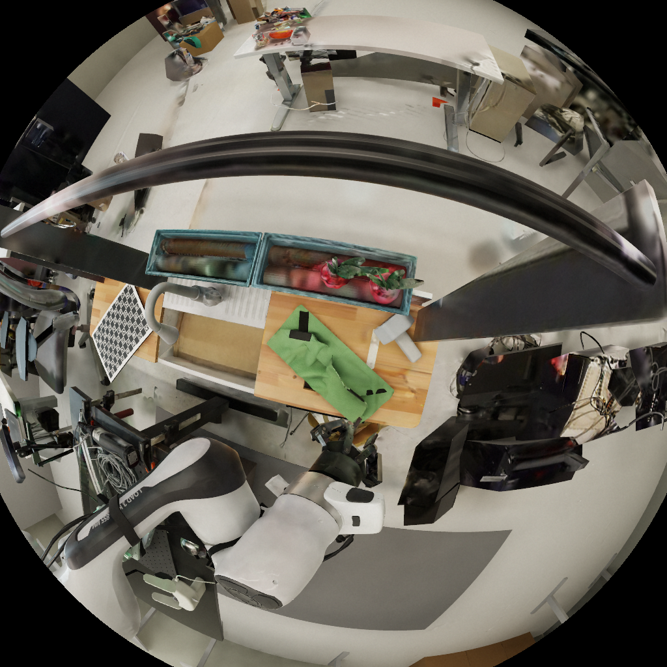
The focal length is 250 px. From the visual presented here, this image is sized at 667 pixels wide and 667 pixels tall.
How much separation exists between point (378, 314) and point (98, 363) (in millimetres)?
1776

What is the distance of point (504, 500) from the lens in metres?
1.051

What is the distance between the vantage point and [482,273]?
108.9 cm

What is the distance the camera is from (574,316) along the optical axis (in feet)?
0.354

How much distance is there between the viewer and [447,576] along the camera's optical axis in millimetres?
1058

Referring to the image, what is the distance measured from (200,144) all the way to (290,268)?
362 mm

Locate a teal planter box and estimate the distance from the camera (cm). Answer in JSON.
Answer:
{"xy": [289, 258], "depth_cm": 41.5}

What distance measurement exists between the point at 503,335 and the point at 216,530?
35.5 cm

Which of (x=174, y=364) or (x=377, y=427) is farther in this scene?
(x=377, y=427)

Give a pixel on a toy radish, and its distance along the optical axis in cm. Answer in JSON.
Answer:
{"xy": [395, 283], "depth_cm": 34.1}

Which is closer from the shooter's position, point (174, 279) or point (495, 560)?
point (174, 279)

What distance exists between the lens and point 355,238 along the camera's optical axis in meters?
1.140

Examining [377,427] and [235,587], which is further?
[377,427]

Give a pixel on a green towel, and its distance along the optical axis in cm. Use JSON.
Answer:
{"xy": [362, 388], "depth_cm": 55.0}

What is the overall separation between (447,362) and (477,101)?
1.590 meters

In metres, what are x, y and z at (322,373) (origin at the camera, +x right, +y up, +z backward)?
(-0.025, -0.087, -0.552)

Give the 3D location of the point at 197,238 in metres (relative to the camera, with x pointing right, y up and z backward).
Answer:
(-0.281, 0.195, -0.449)

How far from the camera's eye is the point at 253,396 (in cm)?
117.0

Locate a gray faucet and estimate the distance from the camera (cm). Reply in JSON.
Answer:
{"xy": [169, 333], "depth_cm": 43.4}

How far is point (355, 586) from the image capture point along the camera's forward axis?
1108 mm

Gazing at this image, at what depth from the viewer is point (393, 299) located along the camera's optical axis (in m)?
0.403
